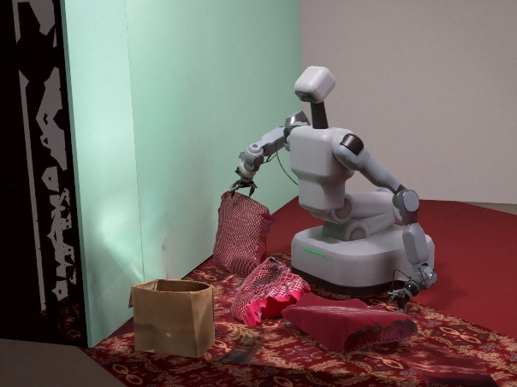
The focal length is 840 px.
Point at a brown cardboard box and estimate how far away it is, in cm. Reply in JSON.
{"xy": [169, 322], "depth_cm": 331.8}
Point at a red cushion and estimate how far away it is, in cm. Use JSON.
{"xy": [345, 325], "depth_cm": 326.7}
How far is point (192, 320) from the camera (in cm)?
329.5
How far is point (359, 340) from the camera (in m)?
3.307
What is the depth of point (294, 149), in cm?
392.8
